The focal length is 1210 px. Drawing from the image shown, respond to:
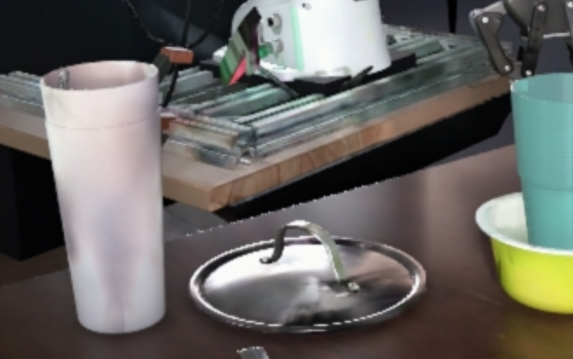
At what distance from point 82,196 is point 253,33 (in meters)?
0.435

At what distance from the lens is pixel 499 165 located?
4.184 feet

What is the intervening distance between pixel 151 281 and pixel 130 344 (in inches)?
1.96

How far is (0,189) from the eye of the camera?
1665 millimetres

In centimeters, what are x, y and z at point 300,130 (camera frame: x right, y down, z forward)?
(1.5, -5.3, 133.1)

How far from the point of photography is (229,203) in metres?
1.233

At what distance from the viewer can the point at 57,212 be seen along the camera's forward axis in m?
1.711

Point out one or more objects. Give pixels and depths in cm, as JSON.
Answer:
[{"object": "teal cup", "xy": [565, 179], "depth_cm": 90.8}, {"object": "silver pot lid", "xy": [319, 292], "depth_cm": 97.2}, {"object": "tall cup", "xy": [109, 129], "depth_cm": 87.4}]

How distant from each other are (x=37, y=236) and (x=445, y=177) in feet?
2.237

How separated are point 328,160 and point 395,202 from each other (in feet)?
0.549

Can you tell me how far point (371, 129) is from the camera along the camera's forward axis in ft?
4.546

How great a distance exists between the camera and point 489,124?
1.576 m

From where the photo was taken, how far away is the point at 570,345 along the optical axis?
0.896m

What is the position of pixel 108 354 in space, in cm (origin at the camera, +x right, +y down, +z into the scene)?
(-13.3, 13.0, 90.8)

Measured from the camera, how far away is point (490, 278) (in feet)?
3.318
